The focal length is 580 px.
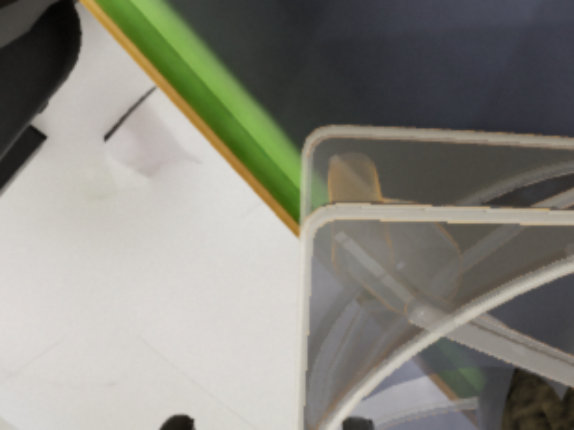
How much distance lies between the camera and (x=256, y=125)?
0.296 ft

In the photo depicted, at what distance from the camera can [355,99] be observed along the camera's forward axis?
8.7 centimetres

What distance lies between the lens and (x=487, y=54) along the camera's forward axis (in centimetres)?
8.2

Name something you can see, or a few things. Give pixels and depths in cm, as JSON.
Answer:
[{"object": "computer fan", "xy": [502, 429], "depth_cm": 10.4}]

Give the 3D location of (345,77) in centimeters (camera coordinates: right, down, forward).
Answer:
(0.9, -2.1, 8.5)

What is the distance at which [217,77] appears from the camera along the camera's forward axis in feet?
0.283

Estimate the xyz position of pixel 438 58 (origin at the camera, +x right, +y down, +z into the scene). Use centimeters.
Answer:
(2.3, -2.4, 8.3)

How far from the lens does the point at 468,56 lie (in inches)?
3.26

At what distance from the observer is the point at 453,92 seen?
0.086 m

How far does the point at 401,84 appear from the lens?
0.086 m

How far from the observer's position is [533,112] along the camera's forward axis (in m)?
0.087
